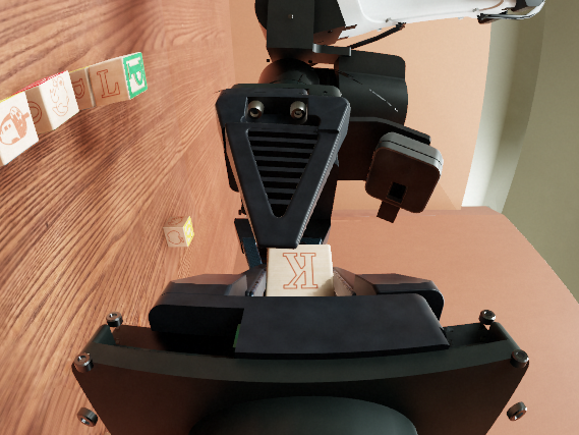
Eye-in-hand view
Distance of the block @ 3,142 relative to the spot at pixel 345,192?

101.1 centimeters

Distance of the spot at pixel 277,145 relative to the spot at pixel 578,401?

77.3 centimeters

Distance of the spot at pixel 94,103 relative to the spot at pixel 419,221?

97.6 centimeters

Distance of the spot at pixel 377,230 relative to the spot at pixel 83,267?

84.3 centimeters

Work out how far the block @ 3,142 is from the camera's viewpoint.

10.4 centimeters

